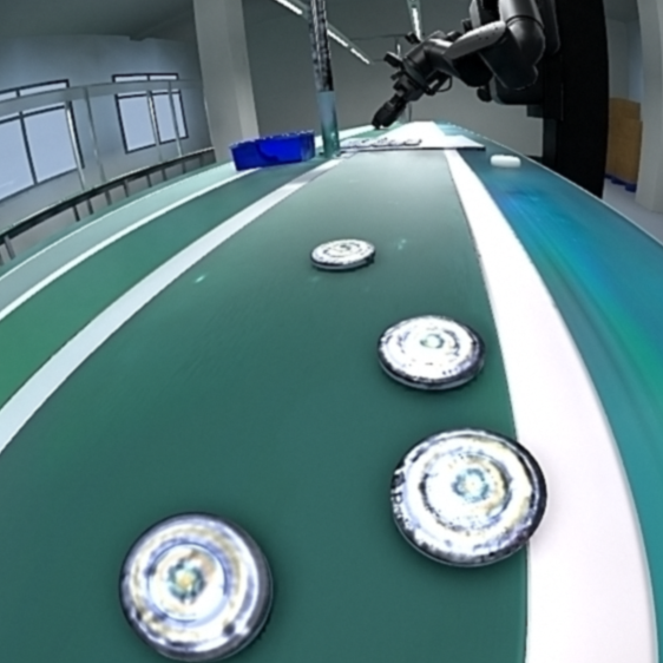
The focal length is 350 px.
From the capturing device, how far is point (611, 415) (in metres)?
0.105

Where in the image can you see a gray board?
(447,146)

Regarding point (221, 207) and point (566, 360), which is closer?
point (566, 360)

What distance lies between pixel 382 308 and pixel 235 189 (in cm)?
50.2

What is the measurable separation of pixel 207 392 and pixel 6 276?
0.619 metres

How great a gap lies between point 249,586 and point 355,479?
4.8 cm

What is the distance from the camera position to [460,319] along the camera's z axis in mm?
169

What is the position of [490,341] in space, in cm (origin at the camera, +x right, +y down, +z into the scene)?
(7.4, 0.5, 15.1)

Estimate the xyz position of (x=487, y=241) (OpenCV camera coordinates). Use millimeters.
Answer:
(123, -70, 247)

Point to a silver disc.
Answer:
(499, 486)

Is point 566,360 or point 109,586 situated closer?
point 109,586

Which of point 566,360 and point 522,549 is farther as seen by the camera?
point 566,360

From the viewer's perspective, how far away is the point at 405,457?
10.1cm

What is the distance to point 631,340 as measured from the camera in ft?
0.447

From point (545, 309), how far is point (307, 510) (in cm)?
15.5

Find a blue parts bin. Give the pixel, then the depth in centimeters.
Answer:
(275, 144), 76.5 centimeters

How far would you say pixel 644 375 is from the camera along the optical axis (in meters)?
0.116

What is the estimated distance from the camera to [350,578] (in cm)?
7.7

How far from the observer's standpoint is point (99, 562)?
0.261ft

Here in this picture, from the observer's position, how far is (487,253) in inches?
9.01
